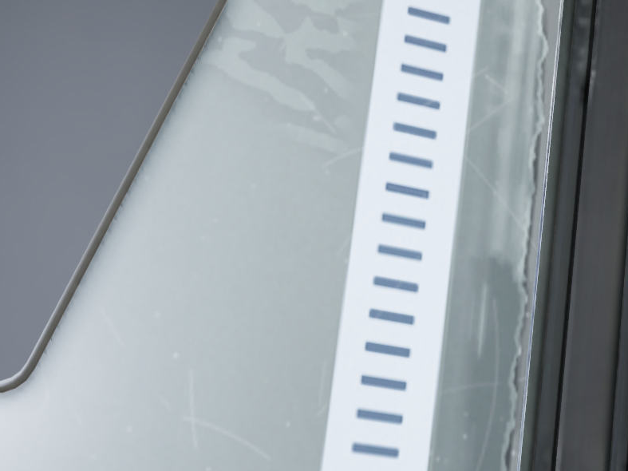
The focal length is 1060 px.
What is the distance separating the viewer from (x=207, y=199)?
13.46 inches

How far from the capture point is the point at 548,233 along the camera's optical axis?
383 millimetres

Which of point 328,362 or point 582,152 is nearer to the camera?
point 328,362

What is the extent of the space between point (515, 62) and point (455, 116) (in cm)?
3.3

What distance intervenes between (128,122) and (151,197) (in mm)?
25

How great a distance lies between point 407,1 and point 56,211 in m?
0.147

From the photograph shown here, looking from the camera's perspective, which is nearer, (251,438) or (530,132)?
(251,438)

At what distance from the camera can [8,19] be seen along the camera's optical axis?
0.323 metres

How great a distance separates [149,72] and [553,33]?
154mm

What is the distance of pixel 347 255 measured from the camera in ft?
1.158

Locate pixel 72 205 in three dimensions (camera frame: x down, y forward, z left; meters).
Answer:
(-0.009, 0.319, 0.073)

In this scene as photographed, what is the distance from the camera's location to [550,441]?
1.238 feet

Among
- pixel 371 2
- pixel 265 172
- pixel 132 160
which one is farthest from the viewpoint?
pixel 371 2

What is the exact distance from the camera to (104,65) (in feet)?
1.080

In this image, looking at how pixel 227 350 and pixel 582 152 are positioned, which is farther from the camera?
pixel 582 152

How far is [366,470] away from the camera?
1.122ft

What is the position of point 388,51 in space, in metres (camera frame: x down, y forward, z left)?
(-0.064, 0.371, -0.026)

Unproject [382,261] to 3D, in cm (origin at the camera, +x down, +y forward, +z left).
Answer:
(0.9, 35.6, -2.3)

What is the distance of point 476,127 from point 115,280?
13.9 cm

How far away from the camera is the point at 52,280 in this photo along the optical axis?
0.313 meters

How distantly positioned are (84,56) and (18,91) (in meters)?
0.023

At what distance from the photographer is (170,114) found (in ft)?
1.126

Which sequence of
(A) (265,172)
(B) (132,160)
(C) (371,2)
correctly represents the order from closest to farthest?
1. (B) (132,160)
2. (A) (265,172)
3. (C) (371,2)
